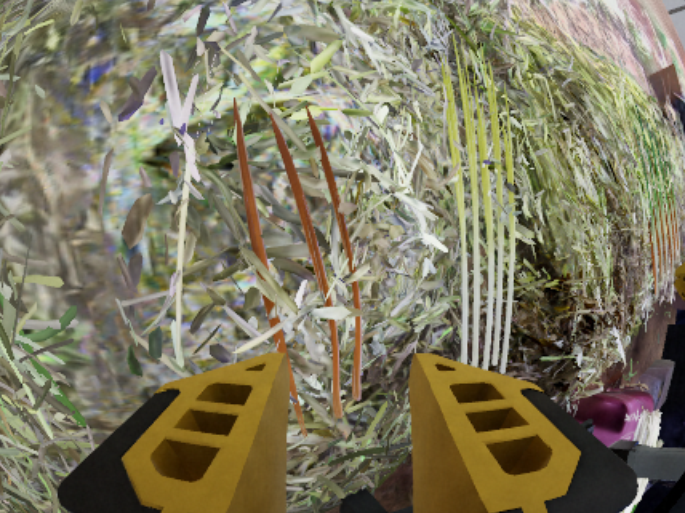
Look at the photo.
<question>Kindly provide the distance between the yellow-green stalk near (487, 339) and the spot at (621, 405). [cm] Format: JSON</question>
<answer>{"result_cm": 51.1}</answer>
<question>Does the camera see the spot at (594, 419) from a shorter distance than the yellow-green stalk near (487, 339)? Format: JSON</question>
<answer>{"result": false}</answer>
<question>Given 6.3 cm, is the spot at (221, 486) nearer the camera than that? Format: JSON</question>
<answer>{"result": true}</answer>
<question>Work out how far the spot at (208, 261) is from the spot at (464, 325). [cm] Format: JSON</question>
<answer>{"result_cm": 35.1}</answer>
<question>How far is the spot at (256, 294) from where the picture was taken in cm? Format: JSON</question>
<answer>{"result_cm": 18.1}</answer>
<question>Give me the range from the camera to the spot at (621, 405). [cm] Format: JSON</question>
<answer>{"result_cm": 55.7}</answer>
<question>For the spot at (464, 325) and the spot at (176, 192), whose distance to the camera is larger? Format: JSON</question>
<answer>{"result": "spot at (464, 325)"}</answer>
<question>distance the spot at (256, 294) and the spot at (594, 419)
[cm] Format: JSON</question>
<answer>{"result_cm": 85.1}</answer>
